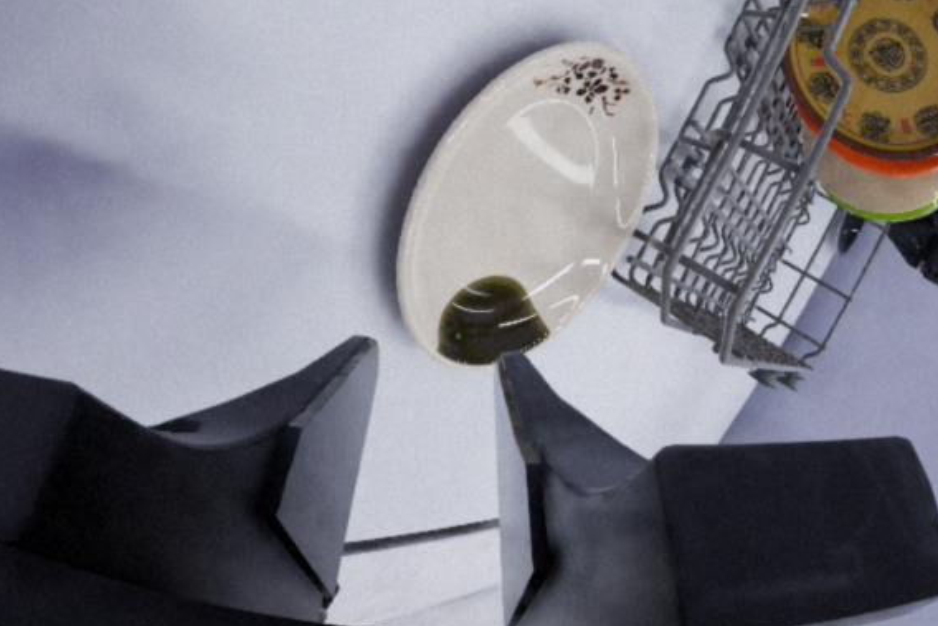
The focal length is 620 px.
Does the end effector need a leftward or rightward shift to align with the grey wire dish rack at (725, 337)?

right

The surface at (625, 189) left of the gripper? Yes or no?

no

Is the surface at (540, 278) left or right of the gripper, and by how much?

34 mm right

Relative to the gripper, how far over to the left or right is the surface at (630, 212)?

80 mm right

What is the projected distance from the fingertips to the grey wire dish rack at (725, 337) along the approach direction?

~63 mm

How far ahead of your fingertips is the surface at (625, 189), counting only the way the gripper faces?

~153 mm

